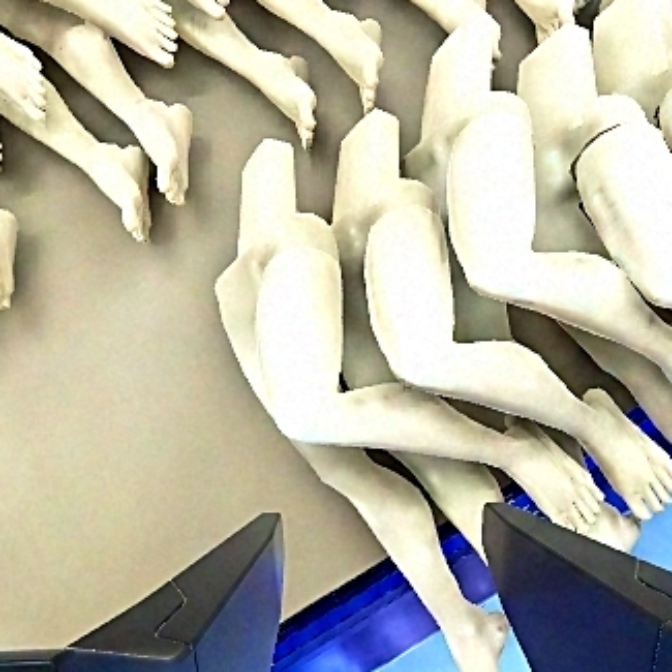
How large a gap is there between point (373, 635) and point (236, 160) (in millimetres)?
192

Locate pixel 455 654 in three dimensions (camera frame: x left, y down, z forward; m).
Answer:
(-0.039, 0.107, 0.148)

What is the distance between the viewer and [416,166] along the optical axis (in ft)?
0.632

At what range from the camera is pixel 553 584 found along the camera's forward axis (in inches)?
2.86

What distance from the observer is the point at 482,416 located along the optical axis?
0.612 feet

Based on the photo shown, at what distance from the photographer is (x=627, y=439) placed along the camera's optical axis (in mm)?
159

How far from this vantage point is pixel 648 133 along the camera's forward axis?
161 millimetres

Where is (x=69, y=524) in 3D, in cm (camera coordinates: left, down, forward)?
(9.8, 7.4, 17.4)

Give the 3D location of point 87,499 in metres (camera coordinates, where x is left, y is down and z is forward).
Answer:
(0.091, 0.065, 0.177)

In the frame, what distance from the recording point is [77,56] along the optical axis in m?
0.213

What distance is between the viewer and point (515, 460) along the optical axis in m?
0.153

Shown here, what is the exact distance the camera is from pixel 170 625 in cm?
5.5

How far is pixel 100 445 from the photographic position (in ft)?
0.602
